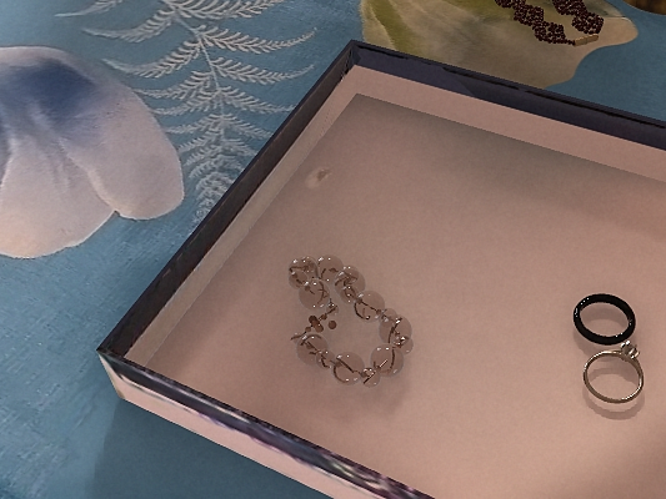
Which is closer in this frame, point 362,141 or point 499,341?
point 499,341

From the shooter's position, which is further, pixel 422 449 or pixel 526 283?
pixel 526 283

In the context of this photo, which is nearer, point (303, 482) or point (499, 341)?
point (303, 482)

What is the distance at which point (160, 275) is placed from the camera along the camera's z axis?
33.2 cm

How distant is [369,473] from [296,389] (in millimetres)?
63

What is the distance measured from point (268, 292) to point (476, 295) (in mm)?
82

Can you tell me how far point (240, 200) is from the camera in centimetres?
36.6

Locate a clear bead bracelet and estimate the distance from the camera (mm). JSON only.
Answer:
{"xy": [314, 295], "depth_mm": 337}

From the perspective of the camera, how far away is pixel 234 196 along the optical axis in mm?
361

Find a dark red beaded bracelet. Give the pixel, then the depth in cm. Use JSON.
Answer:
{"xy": [581, 26], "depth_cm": 45.3}

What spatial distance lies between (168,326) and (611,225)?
181 millimetres

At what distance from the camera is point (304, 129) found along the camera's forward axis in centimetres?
39.7

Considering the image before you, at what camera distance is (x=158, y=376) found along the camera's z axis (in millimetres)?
303

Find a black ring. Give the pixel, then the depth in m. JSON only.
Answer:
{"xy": [580, 328], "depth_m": 0.333}

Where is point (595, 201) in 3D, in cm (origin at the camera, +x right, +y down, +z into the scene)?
(10.9, -2.0, 37.9)

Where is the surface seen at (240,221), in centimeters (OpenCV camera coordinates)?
(-3.8, -1.1, 37.2)

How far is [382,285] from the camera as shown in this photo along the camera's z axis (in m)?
0.359

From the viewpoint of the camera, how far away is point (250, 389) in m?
0.332

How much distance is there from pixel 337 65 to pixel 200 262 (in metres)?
0.115

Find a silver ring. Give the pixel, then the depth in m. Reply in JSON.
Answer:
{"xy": [631, 351], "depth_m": 0.323}

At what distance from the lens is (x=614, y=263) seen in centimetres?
35.7
